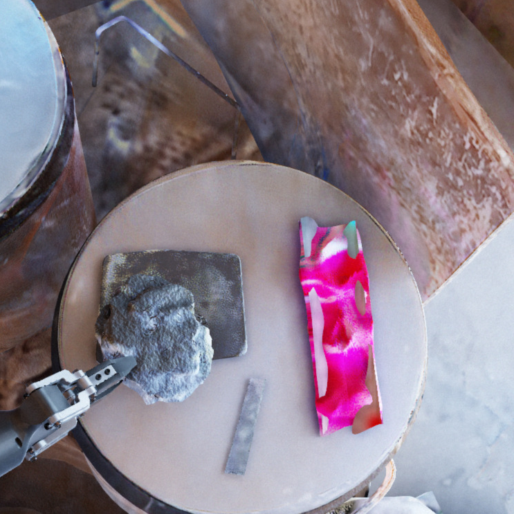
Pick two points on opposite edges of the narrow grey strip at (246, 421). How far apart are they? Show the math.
True size ≈ 9.6 cm
Edge pixels: (234, 474), (256, 378)
Size in the image = √((256 − 234)² + (474 − 378)²) = 98 px
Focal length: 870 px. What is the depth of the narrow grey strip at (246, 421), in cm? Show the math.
Depth = focal length × true size ÷ size in the image = 870 × 9.6 ÷ 98 = 85.2 cm
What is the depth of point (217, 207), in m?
0.941
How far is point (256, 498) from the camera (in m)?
0.847
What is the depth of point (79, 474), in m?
1.626
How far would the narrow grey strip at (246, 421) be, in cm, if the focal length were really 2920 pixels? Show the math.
Depth = focal length × true size ÷ size in the image = 2920 × 9.6 ÷ 98 = 286.0 cm
